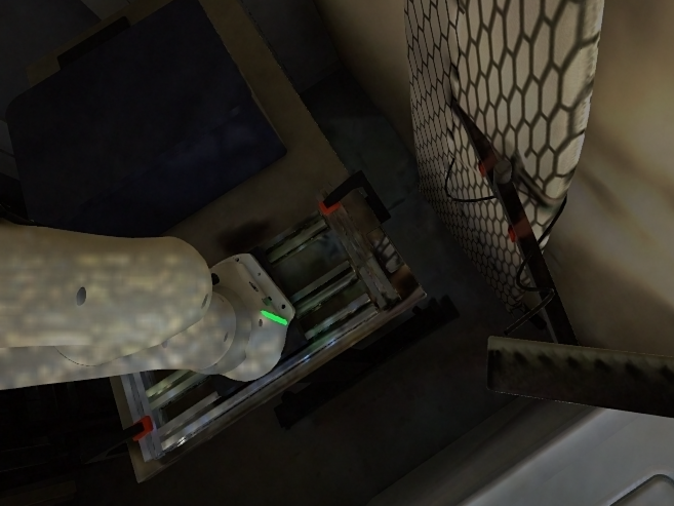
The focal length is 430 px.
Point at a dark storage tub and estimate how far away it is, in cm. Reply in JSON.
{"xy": [94, 131], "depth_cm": 77.6}
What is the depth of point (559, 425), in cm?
57.6
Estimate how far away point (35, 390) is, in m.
1.590
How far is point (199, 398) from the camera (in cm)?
78.7
